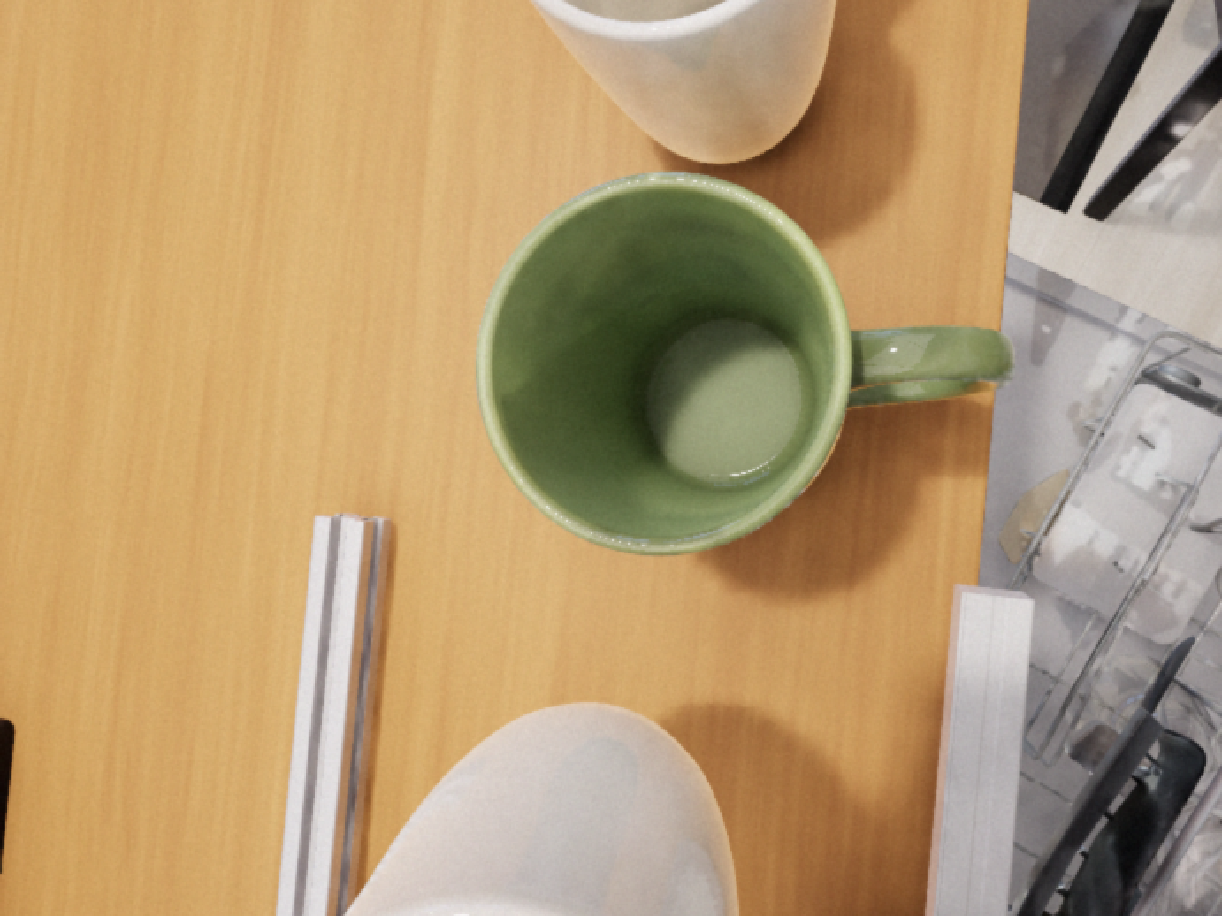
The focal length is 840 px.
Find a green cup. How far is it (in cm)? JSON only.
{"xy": [658, 297], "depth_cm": 25.9}
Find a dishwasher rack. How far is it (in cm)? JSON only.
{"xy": [1123, 863], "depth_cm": 33.8}
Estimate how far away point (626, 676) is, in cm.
29.3
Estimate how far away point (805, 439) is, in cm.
27.2
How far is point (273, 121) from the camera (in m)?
0.33
